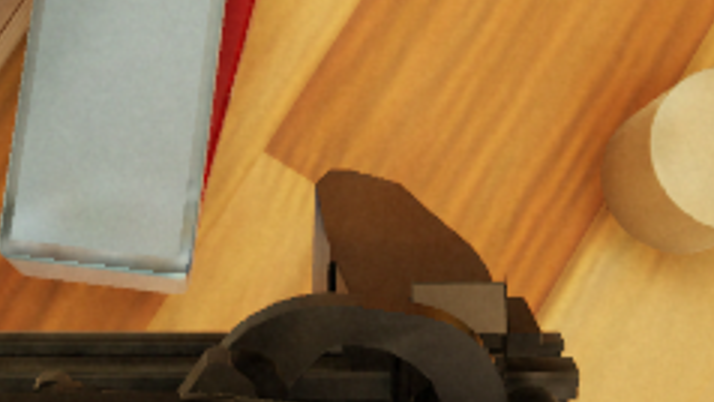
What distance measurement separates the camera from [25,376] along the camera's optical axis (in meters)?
0.149

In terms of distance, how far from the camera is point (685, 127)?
0.248 metres

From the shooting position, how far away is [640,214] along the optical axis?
261mm

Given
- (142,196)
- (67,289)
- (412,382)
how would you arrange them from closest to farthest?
(412,382) < (142,196) < (67,289)

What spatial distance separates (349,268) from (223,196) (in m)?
0.110

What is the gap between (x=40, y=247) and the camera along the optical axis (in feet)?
0.668

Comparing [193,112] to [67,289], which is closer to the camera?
[193,112]

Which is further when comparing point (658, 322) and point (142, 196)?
point (658, 322)

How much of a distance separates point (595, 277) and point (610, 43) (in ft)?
0.145

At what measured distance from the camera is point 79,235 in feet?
0.671

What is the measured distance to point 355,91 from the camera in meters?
0.273

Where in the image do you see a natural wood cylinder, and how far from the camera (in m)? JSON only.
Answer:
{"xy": [697, 139], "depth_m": 0.247}

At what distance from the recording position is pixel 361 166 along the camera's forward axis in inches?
10.66

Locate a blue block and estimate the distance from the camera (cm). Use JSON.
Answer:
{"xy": [133, 124], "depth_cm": 20.8}

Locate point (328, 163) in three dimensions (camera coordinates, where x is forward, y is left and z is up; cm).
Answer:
(27.0, 0.5, 0.7)

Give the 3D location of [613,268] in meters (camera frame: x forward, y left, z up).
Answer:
(0.273, -0.046, -0.012)

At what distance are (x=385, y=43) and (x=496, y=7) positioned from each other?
0.073 ft

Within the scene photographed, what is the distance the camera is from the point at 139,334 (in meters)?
0.158

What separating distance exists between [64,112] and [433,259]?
0.069 meters
